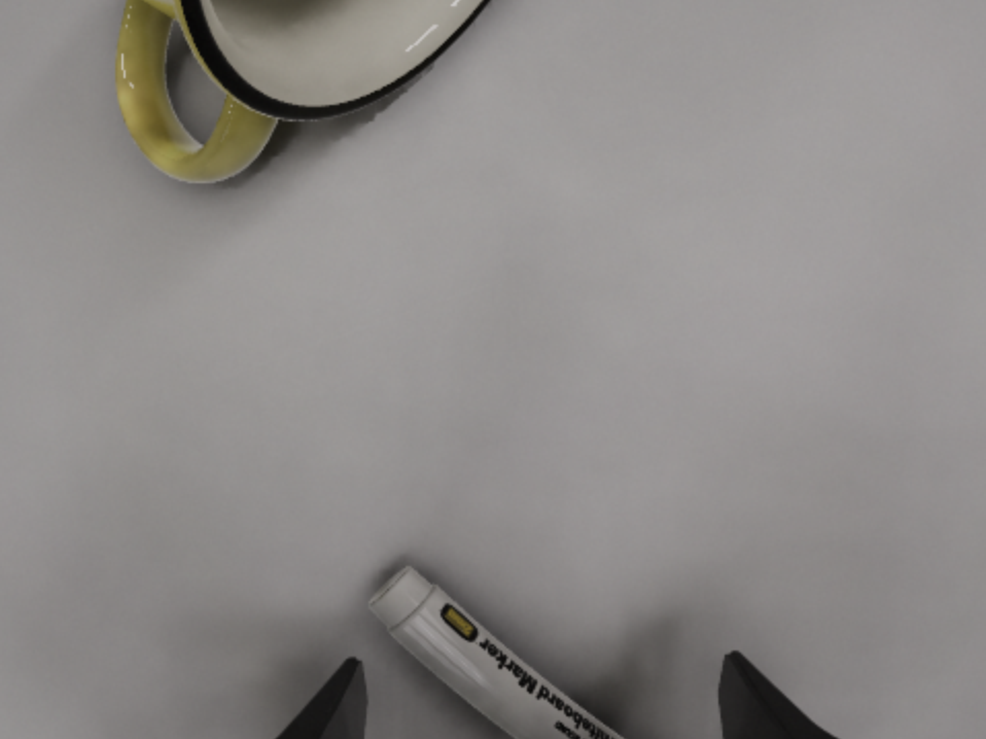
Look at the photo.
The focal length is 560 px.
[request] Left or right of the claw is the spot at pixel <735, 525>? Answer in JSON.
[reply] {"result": "right"}
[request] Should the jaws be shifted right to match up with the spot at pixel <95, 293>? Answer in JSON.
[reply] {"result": false}
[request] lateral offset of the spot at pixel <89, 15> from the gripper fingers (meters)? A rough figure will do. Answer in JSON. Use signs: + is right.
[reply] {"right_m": -0.15}
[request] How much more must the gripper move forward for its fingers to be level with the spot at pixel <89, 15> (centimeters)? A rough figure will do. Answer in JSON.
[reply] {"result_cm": 4}
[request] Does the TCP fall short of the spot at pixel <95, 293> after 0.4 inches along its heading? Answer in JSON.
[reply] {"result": true}
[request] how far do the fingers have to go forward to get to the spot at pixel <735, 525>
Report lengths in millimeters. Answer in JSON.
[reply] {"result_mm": 24}
